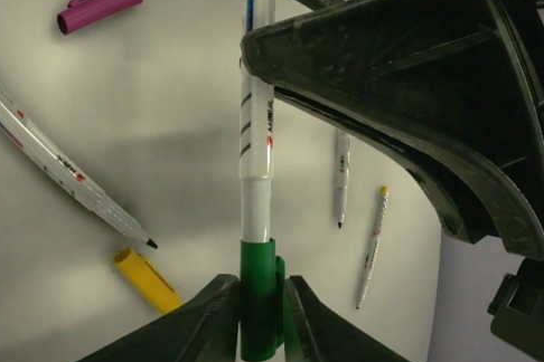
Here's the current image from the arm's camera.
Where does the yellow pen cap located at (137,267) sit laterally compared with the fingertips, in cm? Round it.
left: 5 cm
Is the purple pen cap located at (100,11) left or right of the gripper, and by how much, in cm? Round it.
left: 7 cm
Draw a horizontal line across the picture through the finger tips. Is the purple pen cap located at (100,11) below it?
no
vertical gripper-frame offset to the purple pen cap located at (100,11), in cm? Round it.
up: 12 cm
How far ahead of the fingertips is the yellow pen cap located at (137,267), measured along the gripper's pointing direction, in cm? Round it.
2 cm
